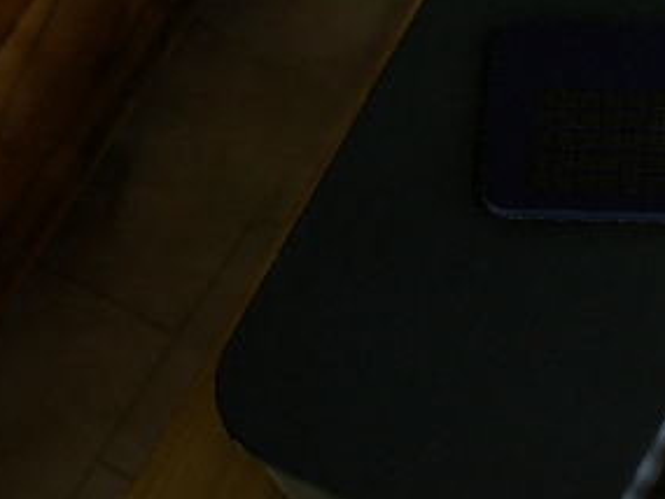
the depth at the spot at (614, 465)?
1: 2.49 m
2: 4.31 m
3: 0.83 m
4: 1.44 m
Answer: 2
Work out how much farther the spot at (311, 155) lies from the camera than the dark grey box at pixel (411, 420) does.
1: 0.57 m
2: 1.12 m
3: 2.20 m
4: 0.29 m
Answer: 2
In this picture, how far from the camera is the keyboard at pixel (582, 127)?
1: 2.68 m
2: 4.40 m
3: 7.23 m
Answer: 2
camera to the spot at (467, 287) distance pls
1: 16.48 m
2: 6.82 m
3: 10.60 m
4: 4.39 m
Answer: 4
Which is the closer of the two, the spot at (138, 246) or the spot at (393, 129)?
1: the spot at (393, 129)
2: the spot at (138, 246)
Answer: 1
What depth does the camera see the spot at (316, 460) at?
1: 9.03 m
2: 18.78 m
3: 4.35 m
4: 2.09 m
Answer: 3
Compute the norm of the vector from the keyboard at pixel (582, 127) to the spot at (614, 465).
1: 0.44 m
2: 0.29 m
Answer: 2
